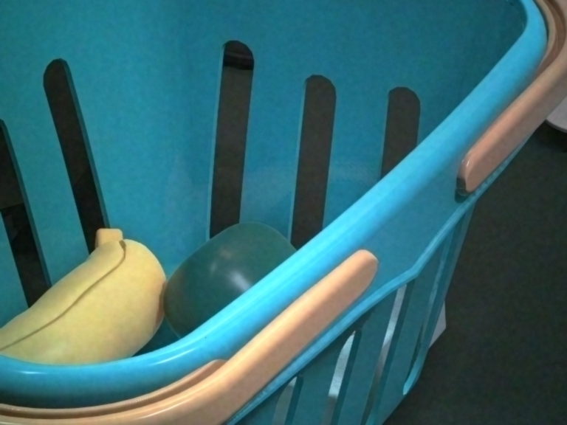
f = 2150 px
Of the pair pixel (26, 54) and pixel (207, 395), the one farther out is pixel (26, 54).
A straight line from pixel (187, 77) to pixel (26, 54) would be 6 centimetres long.
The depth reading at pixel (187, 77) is 70 centimetres.
